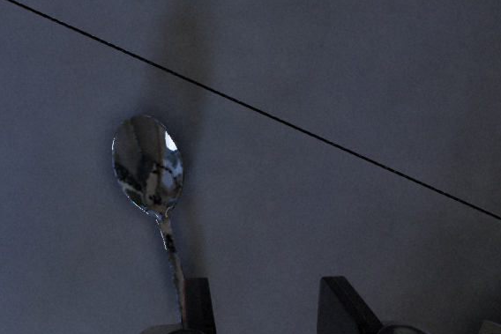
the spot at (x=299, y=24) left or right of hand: Right.
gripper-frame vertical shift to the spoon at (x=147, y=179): Up: 0.3 inches.
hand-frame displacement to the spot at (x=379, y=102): Right: 3.5 inches, then up: 1.9 inches, then forward: 6.3 inches.
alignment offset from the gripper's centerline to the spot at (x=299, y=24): Right: 1.7 inches, then up: 3.5 inches.
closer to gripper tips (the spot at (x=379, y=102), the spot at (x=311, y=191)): The spot at (x=311, y=191).
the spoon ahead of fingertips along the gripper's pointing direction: 5.8 inches.
